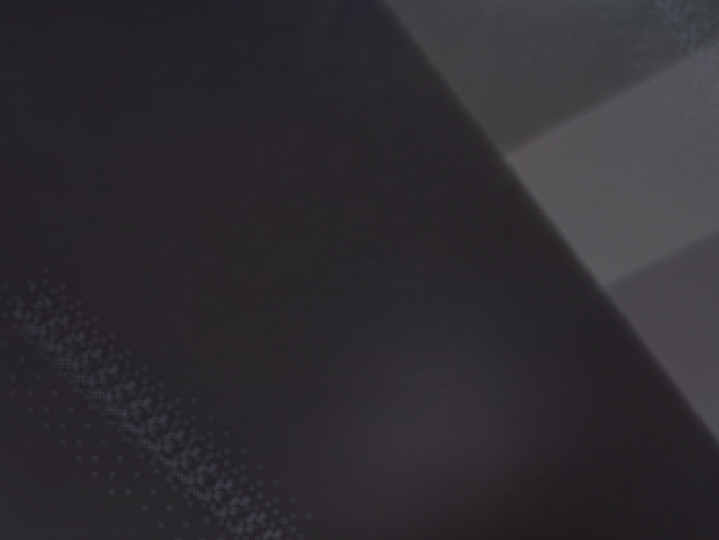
### Find the distance between the point at (303, 384) and the camera. A rough figure will do. Say it as you would aloud.
ten centimetres

### What's the camera depth reading for the point at (245, 245)? A rough figure will do. Say it as you would aloud.
nine centimetres

### What's the camera's distance to the point at (541, 389)? A rough figure will do. Say it as you would aloud.
ten centimetres

### Please report how much more distance separates the camera from the point at (83, 479) than from the point at (130, 17). A rough figure will do. Say it as you would aloud.
two centimetres

### Distance from camera to the point at (440, 237): does it exceed 5.8 centimetres?
yes

### Tell me how far into the scene the point at (74, 222) sits, measured from the camera. A rough figure will do. Say it as you would aloud.
nine centimetres

### What's the 3D distance the point at (83, 479) to the point at (130, 17)? A rough figure will do. Say it as you would aloud.
three centimetres

### Can you estimate how far the point at (440, 237) is from the point at (245, 245)? A rough figure will do. Say it as you would aloud.
one centimetre

